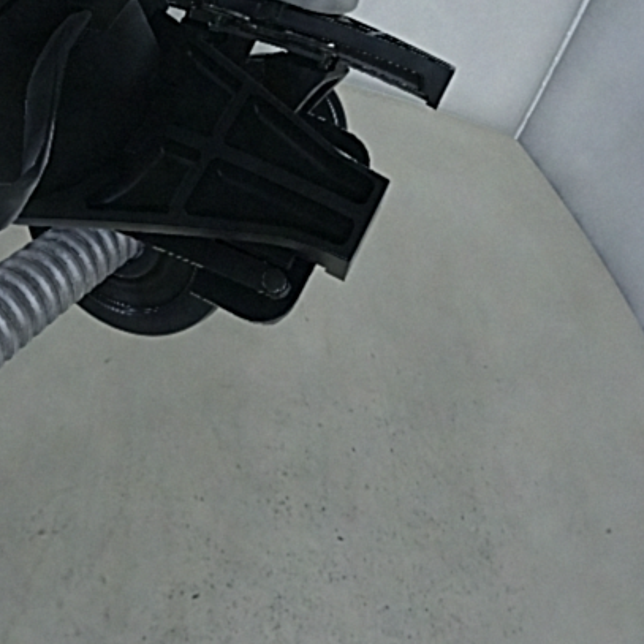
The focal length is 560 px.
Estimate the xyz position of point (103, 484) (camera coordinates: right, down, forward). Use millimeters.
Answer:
(-106, 79, 250)

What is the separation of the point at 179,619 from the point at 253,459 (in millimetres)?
96

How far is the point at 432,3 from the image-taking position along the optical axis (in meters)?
0.664

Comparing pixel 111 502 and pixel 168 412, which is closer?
pixel 111 502

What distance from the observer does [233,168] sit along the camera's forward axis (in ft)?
0.375

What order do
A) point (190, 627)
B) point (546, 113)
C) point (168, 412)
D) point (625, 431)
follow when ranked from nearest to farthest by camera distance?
point (190, 627)
point (168, 412)
point (625, 431)
point (546, 113)

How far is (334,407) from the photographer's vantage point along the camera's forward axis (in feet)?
1.088

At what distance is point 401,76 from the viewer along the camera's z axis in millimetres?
224

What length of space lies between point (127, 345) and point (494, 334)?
0.280 meters

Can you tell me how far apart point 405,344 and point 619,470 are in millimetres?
195

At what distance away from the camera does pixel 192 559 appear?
0.785 ft

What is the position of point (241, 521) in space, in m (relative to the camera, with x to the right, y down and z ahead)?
(-0.039, 0.098, 0.261)

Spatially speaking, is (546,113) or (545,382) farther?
(546,113)

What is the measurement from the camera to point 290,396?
0.327 meters

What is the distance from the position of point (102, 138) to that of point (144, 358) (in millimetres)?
224

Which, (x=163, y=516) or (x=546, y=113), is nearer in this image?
(x=163, y=516)

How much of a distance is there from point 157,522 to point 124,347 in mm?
112

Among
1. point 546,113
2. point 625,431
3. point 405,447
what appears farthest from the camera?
point 546,113

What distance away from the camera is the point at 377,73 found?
0.226 meters

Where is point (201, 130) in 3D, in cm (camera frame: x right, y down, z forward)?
(-2.6, -4.3, 11.8)

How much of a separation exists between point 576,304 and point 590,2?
47.3 cm

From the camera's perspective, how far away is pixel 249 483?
0.911ft

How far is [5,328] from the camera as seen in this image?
0.128m
